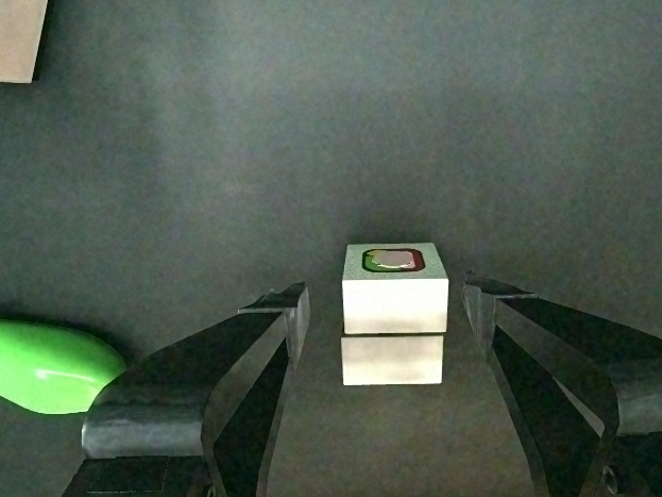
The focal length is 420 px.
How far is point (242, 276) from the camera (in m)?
0.182
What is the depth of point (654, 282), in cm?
18.3
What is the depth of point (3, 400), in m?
0.205
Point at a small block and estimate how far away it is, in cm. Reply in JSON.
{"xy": [375, 299], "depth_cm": 14.4}
